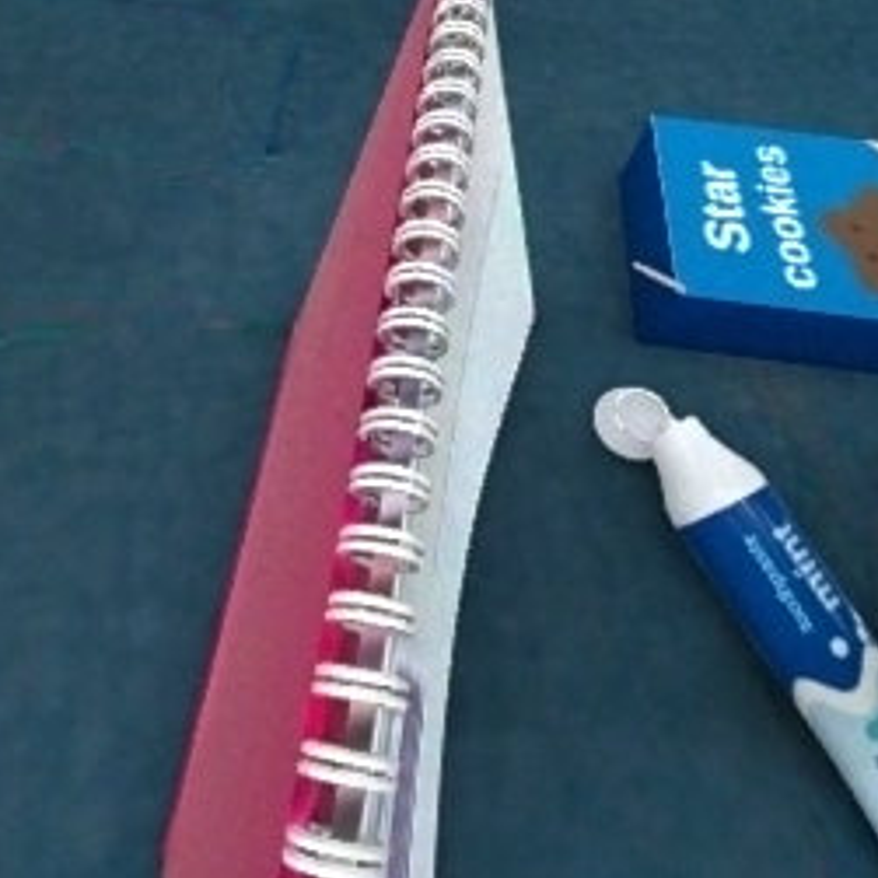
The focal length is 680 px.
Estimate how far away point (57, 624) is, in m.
0.23
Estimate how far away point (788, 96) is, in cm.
36.7
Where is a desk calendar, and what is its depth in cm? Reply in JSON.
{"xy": [393, 484], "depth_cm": 8.9}
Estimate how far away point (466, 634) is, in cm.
23.7
